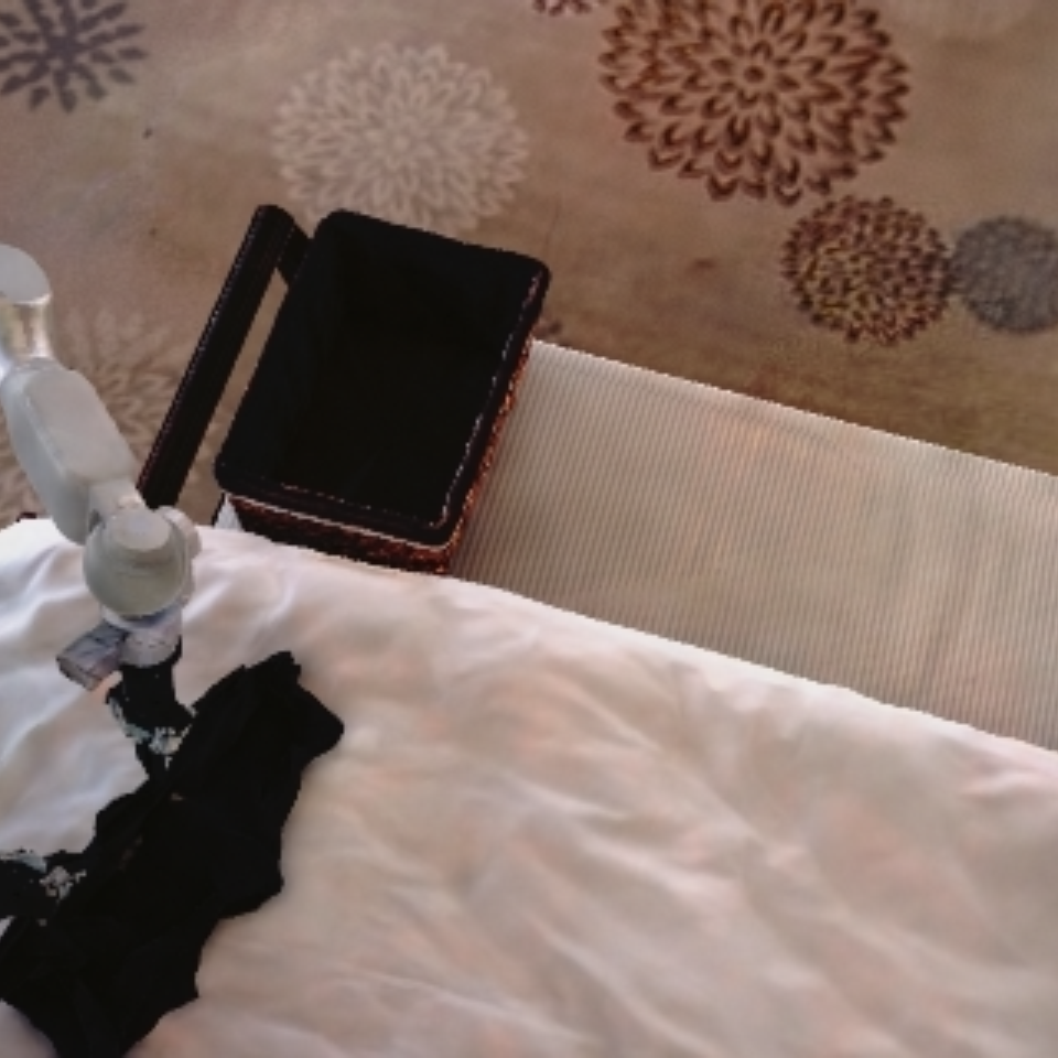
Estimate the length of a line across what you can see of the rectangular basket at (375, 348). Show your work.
Real span ~ 31.6 cm
Opposite edges: (265, 345), (498, 436)
Apparent span = sqrt((498 - 265)**2 + (436 - 345)**2) = 250 px
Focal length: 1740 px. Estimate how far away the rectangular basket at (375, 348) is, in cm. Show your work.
Distance from the camera = focal length * real span / apparent span = 1740 * 31.6 / 250 = 219.9 cm
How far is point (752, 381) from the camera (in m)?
2.990
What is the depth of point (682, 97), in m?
3.235
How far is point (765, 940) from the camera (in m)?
1.972
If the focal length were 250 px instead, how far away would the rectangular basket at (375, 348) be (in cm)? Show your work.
Distance from the camera = focal length * real span / apparent span = 250 * 31.6 / 250 = 31.6 cm
